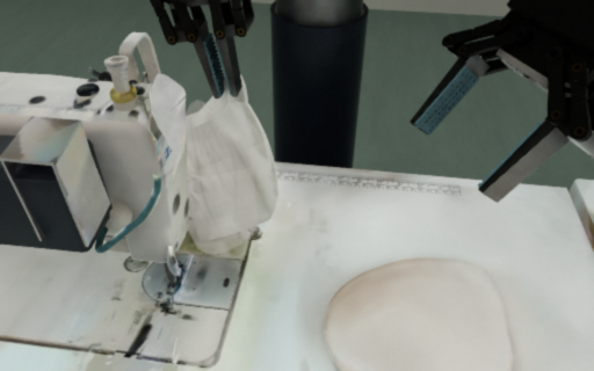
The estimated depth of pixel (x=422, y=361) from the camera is 42 centimetres.
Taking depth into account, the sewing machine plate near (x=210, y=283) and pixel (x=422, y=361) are 22 centimetres apart.
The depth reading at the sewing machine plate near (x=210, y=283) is 52 centimetres.
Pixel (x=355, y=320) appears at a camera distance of 45 centimetres.
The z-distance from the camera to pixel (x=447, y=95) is 41 centimetres.
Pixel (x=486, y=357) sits 44 centimetres from the camera.
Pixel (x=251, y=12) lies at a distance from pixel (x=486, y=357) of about 38 centimetres.
